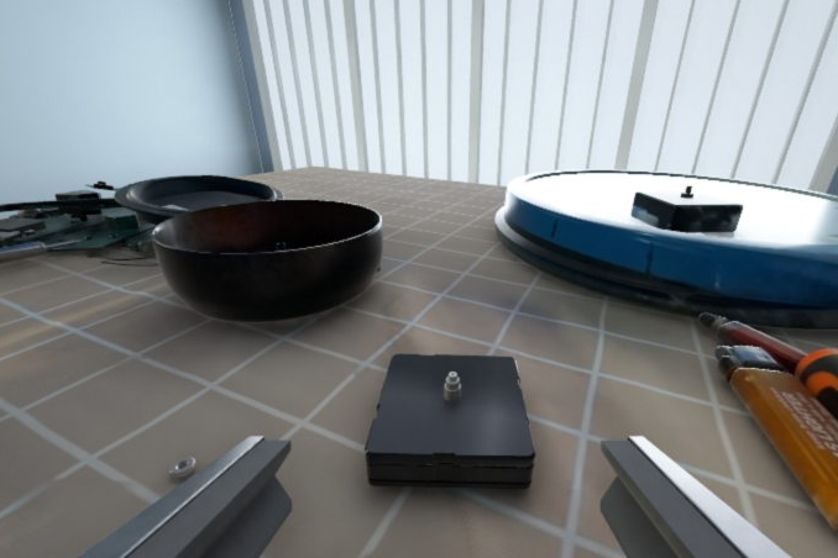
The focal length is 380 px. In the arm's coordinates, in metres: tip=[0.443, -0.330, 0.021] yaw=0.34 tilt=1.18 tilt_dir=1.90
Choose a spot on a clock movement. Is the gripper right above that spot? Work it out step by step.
Clock movement: pixel (718, 217)
Going straight down, the gripper lands at: (448, 490)
Offset right in the image: about 0.177 m
Offset up in the image: about 0.163 m
Image right, in the arm's axes = (cos(yaw), sin(yaw)) = (cos(0.34), sin(0.34)) = (0.943, 0.333)
Image up, in the arm's axes = (-sin(yaw), cos(yaw)) = (-0.333, 0.943)
Move = offset right * image right + offset up * image up = 0.177 * (0.943, 0.333) + 0.163 * (-0.333, 0.943) = (0.113, 0.213) m
Target = tip + move = (0.443, -0.330) + (0.113, 0.213) = (0.556, -0.117) m
Length of the move = sqrt(0.113^2 + 0.213^2) = 0.241 m
Lined up (within 0.02 m)? 0.241 >= 0.02, so no
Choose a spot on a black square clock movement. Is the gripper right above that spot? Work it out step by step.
Black square clock movement: pixel (446, 404)
Going straight down, the gripper lands at: (448, 490)
Offset right in the image: about -0.001 m
Offset up in the image: about 0.024 m
Image right, in the arm's axes = (cos(yaw), sin(yaw)) = (cos(0.34), sin(0.34)) = (0.943, 0.333)
Image up, in the arm's axes = (-sin(yaw), cos(yaw)) = (-0.333, 0.943)
Move = offset right * image right + offset up * image up = -0.001 * (0.943, 0.333) + 0.024 * (-0.333, 0.943) = (-0.009, 0.022) m
Target = tip + move = (0.443, -0.330) + (-0.009, 0.022) = (0.434, -0.308) m
Length of the move = sqrt((-0.009)^2 + 0.022^2) = 0.024 m
Lined up (within 0.02 m)? 0.024 >= 0.02, so no
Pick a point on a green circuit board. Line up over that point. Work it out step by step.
Green circuit board: pixel (119, 233)
Going straight down, the gripper lands at: (448, 490)
Offset right in the image: about -0.311 m
Offset up in the image: about 0.249 m
Image right, in the arm's axes = (cos(yaw), sin(yaw)) = (cos(0.34), sin(0.34)) = (0.943, 0.333)
Image up, in the arm's axes = (-sin(yaw), cos(yaw)) = (-0.333, 0.943)
Move = offset right * image right + offset up * image up = -0.311 * (0.943, 0.333) + 0.249 * (-0.333, 0.943) = (-0.376, 0.131) m
Target = tip + move = (0.443, -0.330) + (-0.376, 0.131) = (0.067, -0.199) m
Length of the move = sqrt((-0.376)^2 + 0.131^2) = 0.398 m
Already lined up (within 0.02 m)? 0.398 >= 0.02, so no
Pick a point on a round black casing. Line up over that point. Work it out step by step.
Round black casing: pixel (257, 280)
Going straight down, the gripper lands at: (448, 490)
Offset right in the image: about -0.102 m
Offset up in the image: about 0.092 m
Image right, in the arm's axes = (cos(yaw), sin(yaw)) = (cos(0.34), sin(0.34)) = (0.943, 0.333)
Image up, in the arm's axes = (-sin(yaw), cos(yaw)) = (-0.333, 0.943)
Move = offset right * image right + offset up * image up = -0.102 * (0.943, 0.333) + 0.092 * (-0.333, 0.943) = (-0.127, 0.053) m
Target = tip + move = (0.443, -0.330) + (-0.127, 0.053) = (0.316, -0.277) m
Length of the move = sqrt((-0.127)^2 + 0.053^2) = 0.138 m
Already lined up (within 0.02 m)? 0.138 >= 0.02, so no
